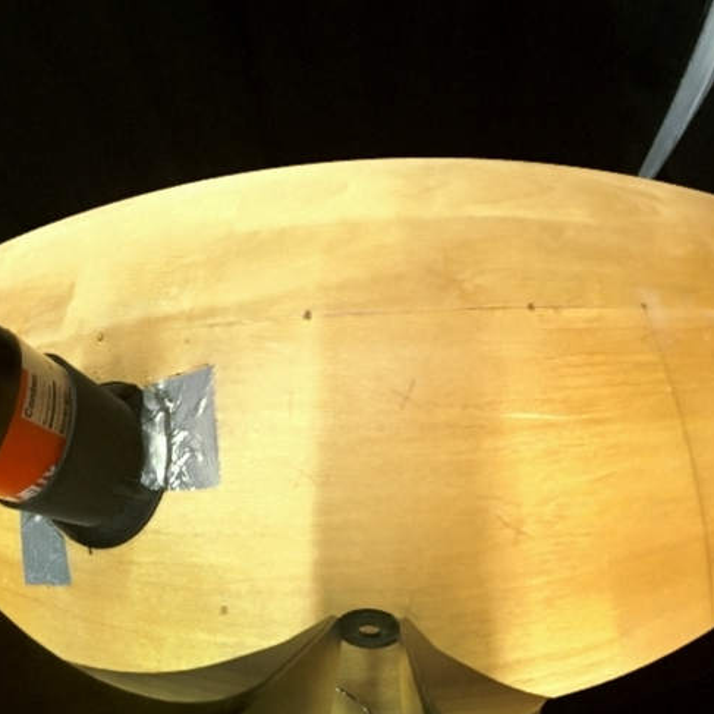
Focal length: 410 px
Say whether the washer at pixel column 380, row 616 is located less than 20 cm from the camera that shot this. -> Yes
How far from the camera would you say the black round holder at pixel column 122, row 434 is, in cm? -> 18.3 cm
What depth would a depth sensor at the camera report for the surface at column 260, row 471, in cm? -> 19.9 cm
So which is further, the surface at column 421, row 415 or the surface at column 90, row 453? -> The surface at column 421, row 415
How far is the surface at column 578, row 412 from me, looking through this camera, in cm? -> 19.7 cm
How long would a straight line from the washer at pixel column 380, row 616 to the black round holder at pixel column 122, row 434 be, in cm? -> 15.9 cm
Determine the distance from the surface at column 260, row 471 to the surface at column 521, row 509. Measure in cm. -> 13.4 cm
Say the depth of the surface at column 632, row 453. Measure in cm. -> 18.3 cm
